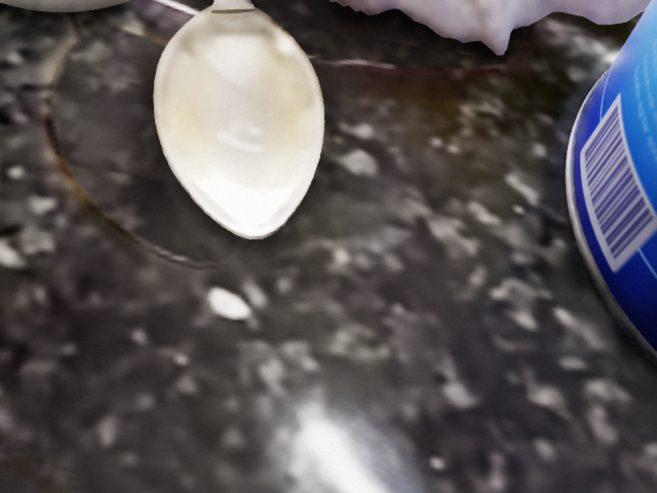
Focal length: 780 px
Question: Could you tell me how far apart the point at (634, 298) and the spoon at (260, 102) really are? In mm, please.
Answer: About 101 mm

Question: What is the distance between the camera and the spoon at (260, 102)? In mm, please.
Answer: About 197 mm

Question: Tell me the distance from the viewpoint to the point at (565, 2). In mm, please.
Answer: About 200 mm

